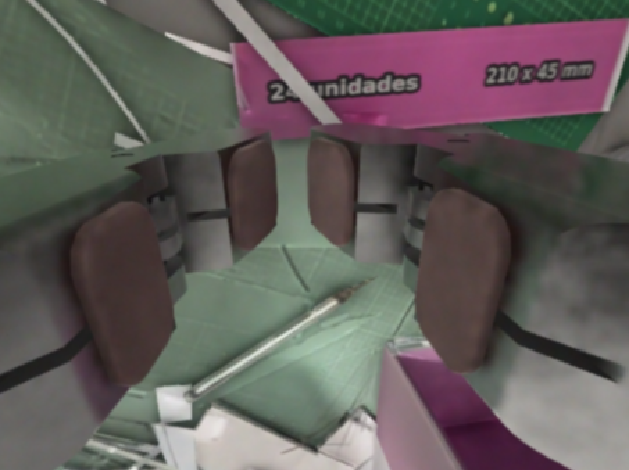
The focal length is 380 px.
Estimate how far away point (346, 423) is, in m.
0.31
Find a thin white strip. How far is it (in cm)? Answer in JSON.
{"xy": [240, 20], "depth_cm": 17.3}
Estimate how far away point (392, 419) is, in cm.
28.0
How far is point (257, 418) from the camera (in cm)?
30.3
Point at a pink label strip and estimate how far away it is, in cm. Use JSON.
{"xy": [585, 58], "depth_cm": 20.3}
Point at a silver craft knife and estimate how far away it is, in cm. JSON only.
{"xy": [220, 377], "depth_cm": 26.6}
